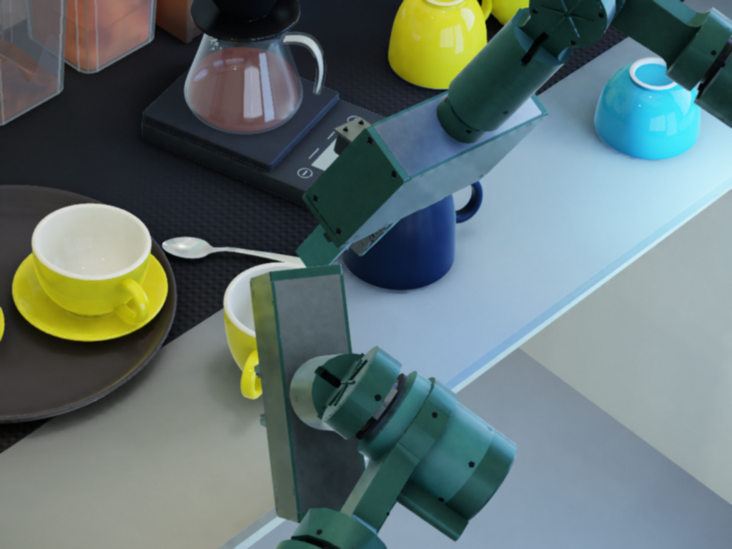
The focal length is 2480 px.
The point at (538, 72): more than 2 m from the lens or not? no
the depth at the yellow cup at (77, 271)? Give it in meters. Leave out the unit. 2.02
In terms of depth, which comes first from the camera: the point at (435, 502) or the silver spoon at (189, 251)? point at (435, 502)
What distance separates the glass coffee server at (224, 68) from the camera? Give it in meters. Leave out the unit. 2.12
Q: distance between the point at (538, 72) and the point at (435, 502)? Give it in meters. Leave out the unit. 0.33
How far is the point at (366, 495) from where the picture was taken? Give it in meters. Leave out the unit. 1.30
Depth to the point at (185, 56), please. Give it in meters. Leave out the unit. 2.28
